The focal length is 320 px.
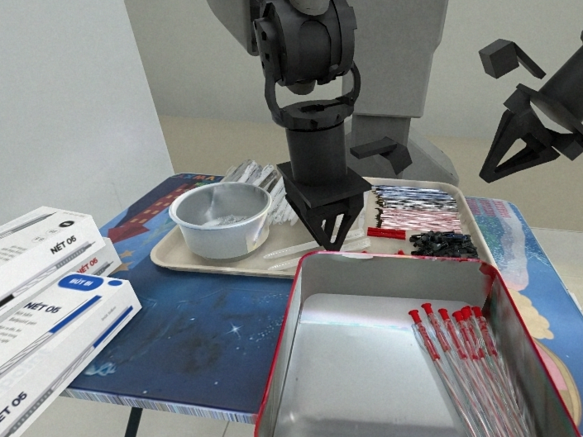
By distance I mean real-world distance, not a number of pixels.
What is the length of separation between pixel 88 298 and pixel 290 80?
261mm

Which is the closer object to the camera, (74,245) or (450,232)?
(74,245)

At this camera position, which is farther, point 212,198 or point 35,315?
point 212,198

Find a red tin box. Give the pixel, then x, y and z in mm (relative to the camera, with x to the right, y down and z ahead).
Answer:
[372, 406], at (64, 148, 235)

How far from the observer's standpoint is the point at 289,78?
0.899 feet

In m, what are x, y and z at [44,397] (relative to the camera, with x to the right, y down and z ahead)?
(-0.184, 0.138, 0.269)

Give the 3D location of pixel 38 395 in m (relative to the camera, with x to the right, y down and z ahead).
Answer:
(-0.184, 0.134, 0.265)

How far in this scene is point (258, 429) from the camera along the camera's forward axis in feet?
0.588

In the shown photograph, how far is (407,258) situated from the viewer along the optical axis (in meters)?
0.304

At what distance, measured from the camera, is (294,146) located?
31.4 centimetres

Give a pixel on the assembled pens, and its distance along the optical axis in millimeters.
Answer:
[485,333], 271 millimeters

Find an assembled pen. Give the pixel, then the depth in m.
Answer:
(475, 362), 0.243 m

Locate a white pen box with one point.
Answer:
[30, 368]

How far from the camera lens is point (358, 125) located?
691 mm

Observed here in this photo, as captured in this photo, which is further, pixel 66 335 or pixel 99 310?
pixel 99 310

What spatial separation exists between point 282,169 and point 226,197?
4.71 inches

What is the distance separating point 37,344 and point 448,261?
0.354 meters

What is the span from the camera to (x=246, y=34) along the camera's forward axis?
314 millimetres

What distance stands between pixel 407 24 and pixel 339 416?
613 millimetres

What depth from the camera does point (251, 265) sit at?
1.311ft

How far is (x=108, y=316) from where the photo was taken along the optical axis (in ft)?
1.047
